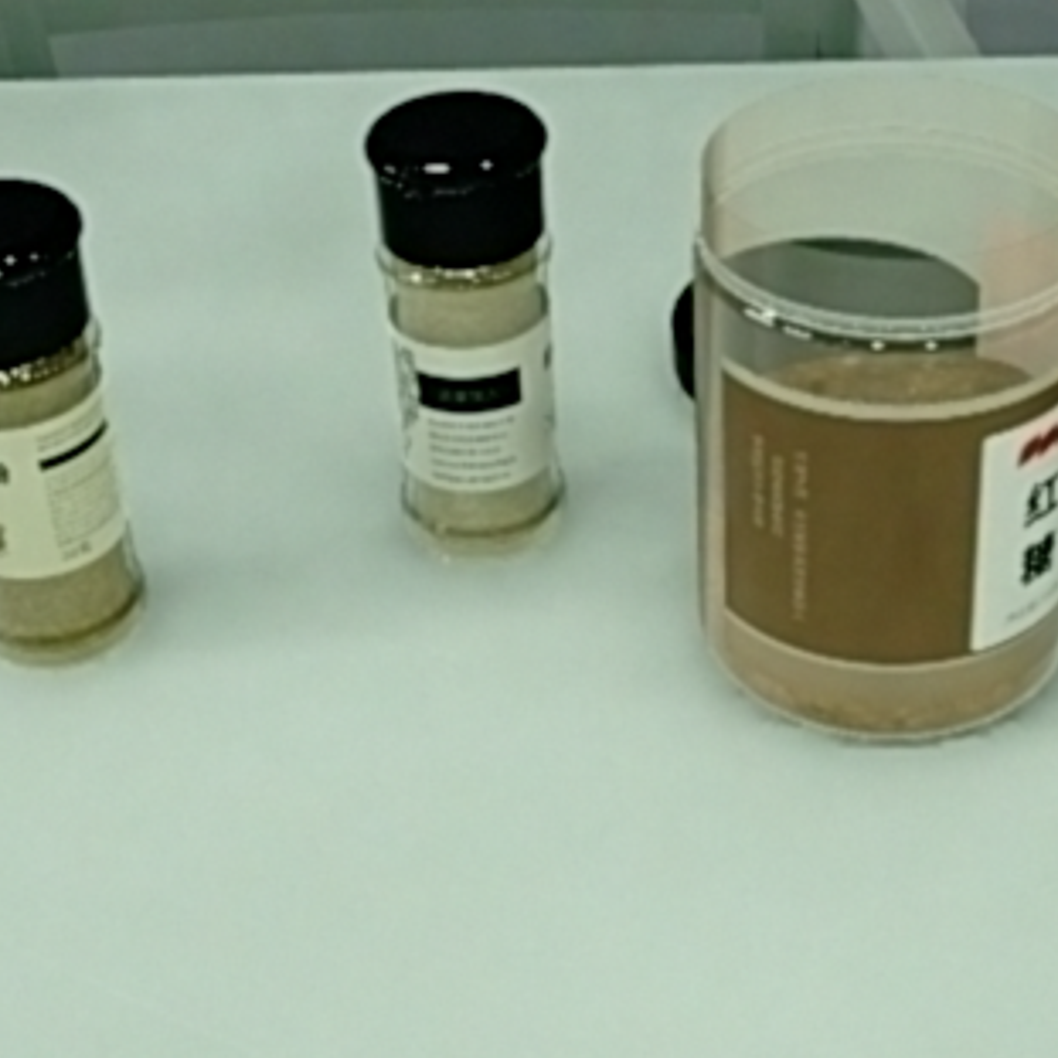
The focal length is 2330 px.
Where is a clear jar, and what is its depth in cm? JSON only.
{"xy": [964, 345], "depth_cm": 44.1}
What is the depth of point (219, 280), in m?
0.674
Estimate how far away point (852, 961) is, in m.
0.445
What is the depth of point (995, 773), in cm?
48.6
